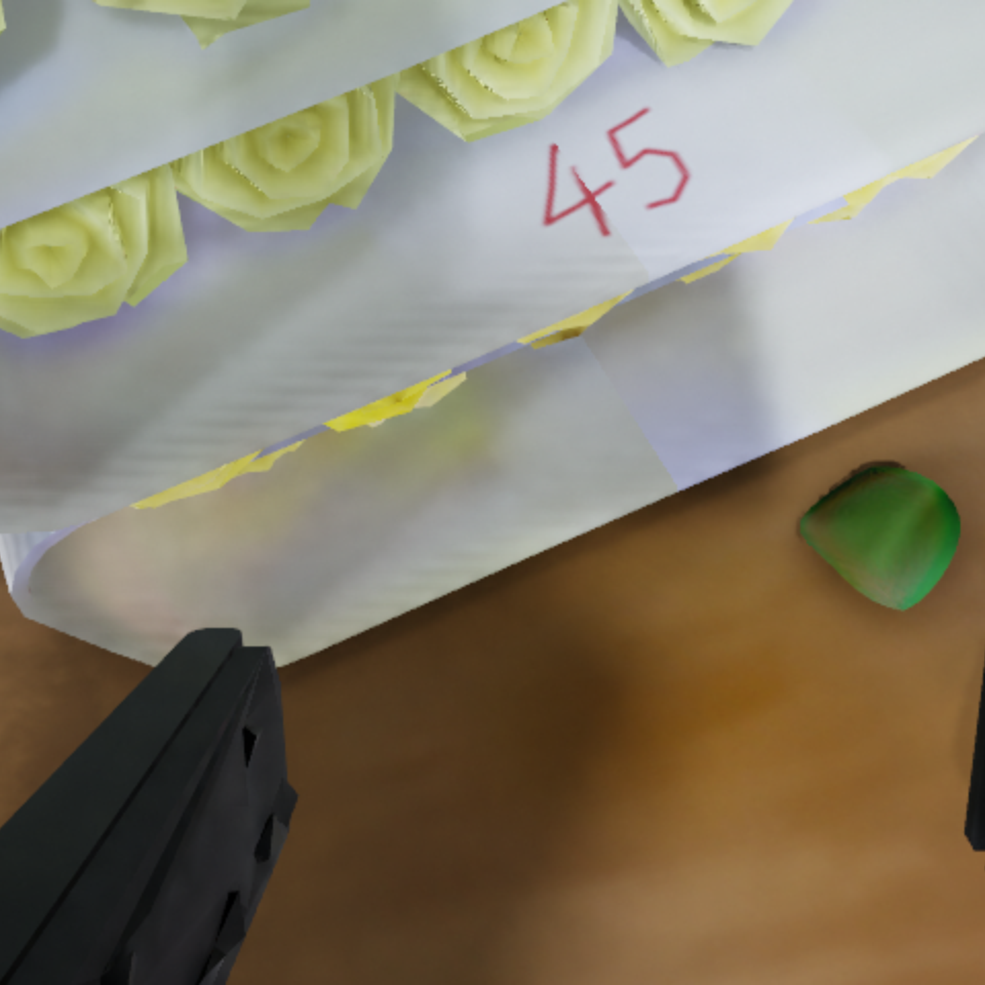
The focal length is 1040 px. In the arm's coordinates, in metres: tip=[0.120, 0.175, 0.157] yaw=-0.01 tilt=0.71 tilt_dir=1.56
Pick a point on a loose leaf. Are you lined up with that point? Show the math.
Loose leaf: at (885, 561)
Going straight down, the gripper lands at: (602, 859)
Error right in the image ≈ 0.056 m
Error up in the image ≈ 0.055 m
Image right, in the arm's axes = (cos(yaw), sin(yaw)) = (cos(-0.01), sin(-0.01)) = (1.000, -0.010)
Image up, in the arm's axes = (-sin(yaw), cos(yaw)) = (0.010, 1.000)
Move = error right · image right + error up · image up = 0.056 · (1.000, -0.010) + 0.055 · (0.010, 1.000) = (0.057, 0.054) m
New position = tip + move = (0.120, 0.175) + (0.057, 0.054) = (0.177, 0.229) m
Length of the move = √(0.057² + 0.054²) = 0.079 m
Lined up (within 0.02 m)? 0.079 ≥ 0.02, so no
